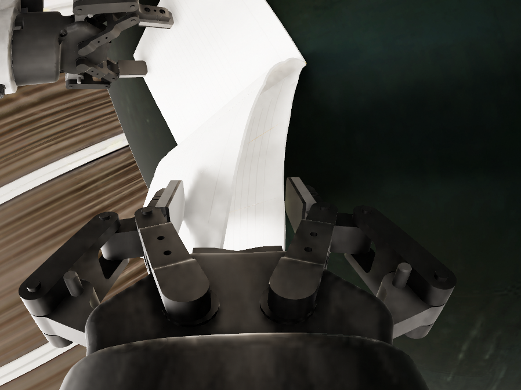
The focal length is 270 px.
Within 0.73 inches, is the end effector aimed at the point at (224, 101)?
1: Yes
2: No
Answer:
2
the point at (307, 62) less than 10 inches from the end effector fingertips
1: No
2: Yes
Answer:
2
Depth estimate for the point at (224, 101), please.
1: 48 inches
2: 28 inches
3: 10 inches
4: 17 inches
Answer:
3
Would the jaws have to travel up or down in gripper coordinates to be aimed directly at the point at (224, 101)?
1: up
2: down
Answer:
1
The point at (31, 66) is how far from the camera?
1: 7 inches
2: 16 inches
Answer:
1
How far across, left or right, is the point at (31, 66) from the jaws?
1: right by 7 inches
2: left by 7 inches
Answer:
2
